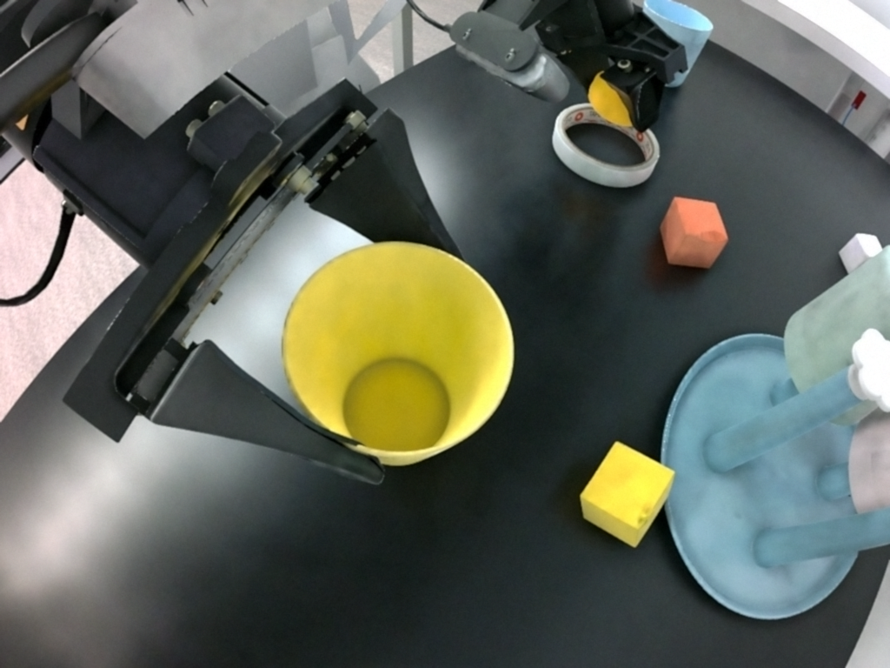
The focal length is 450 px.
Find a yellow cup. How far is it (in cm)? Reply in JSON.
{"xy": [397, 345], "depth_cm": 21.6}
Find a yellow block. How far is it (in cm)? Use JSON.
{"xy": [634, 507], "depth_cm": 18.4}
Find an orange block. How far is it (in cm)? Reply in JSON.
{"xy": [700, 223], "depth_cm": 26.8}
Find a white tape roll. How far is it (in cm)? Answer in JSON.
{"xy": [647, 140], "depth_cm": 33.4}
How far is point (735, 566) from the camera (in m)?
0.199
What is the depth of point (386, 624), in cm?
19.7
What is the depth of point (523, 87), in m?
0.205
